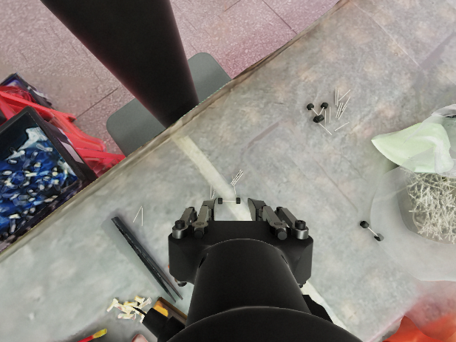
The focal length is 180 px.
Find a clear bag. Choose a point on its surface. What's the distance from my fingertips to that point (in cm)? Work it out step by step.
Where the fingertips would meet: at (232, 201), depth ≈ 23.2 cm
Clear bag: at (424, 215), depth ≈ 16.7 cm
Ahead = object depth − fingertip depth = 16.7 − 23.2 = -6.5 cm
Right of the fingertips ≈ 17.5 cm
Down from the fingertips ≈ 0.2 cm
Total distance = √(ahead² + right² + down²) = √((-6.5)² + 17.5² + 0.2²) = 18.7 cm
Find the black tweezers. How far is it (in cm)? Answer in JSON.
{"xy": [151, 266], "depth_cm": 23.5}
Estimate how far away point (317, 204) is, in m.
0.242
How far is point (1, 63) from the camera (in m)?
1.140
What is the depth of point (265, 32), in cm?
109.9
